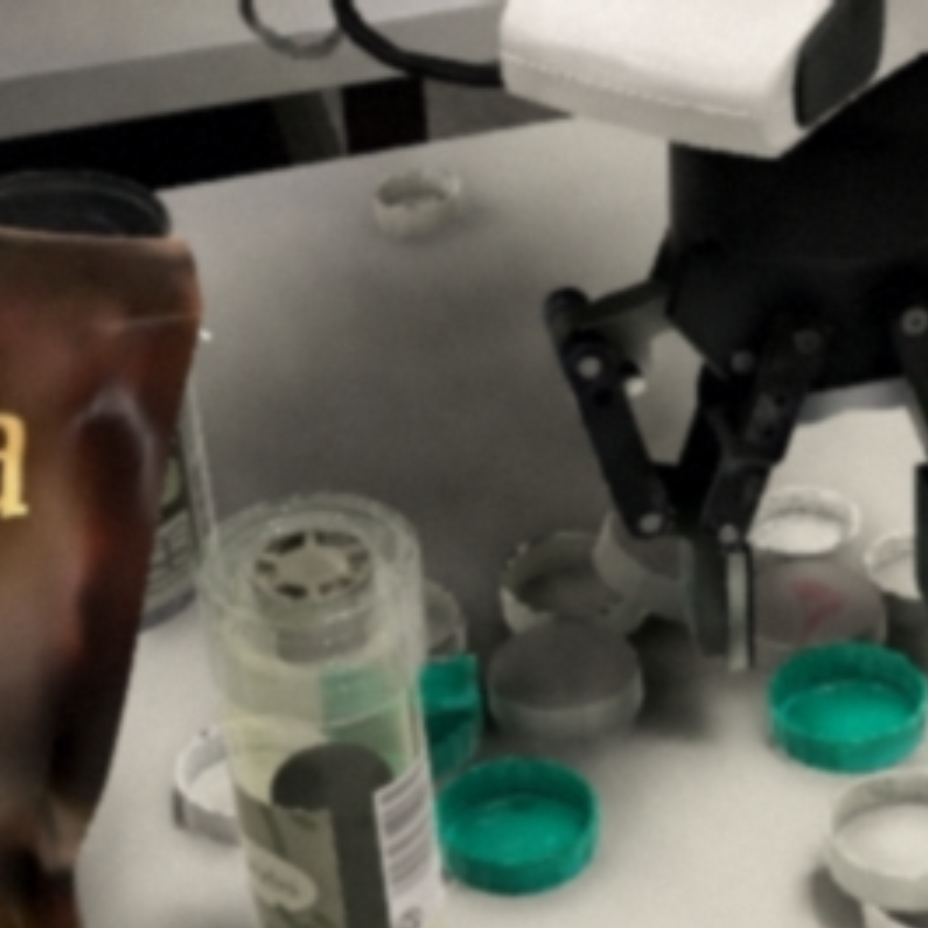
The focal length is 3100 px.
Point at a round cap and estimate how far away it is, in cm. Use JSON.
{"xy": [432, 211], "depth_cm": 100.9}
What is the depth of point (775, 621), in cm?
81.0
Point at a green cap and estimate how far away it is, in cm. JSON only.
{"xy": [835, 695], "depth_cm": 80.1}
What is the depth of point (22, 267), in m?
0.664
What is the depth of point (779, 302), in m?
0.702
